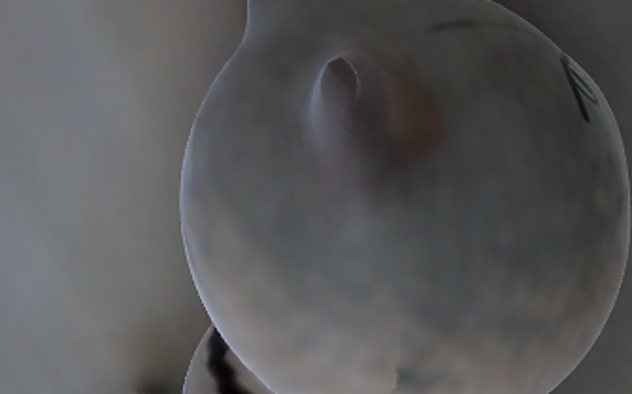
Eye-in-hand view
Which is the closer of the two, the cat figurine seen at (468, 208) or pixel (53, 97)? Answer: the cat figurine seen at (468, 208)
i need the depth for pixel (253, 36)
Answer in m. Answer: 0.099 m
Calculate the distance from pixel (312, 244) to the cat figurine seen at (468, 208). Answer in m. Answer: 0.013 m
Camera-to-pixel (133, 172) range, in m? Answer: 0.133 m
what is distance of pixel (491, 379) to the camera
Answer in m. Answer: 0.086 m
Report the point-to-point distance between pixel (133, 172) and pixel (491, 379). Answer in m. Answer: 0.064 m
